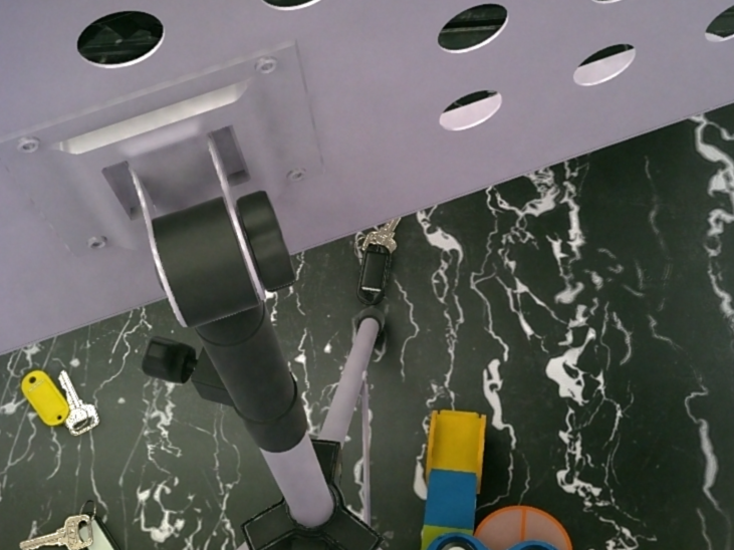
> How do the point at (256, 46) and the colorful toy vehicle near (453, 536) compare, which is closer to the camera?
point at (256, 46)
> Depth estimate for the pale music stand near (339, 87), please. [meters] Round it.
0.32
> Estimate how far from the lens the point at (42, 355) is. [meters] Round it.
0.87
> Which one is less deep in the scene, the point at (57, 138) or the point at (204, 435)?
point at (57, 138)
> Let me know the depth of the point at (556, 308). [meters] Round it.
0.86
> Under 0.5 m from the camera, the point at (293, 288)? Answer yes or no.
no
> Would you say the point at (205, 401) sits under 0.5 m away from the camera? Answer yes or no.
no
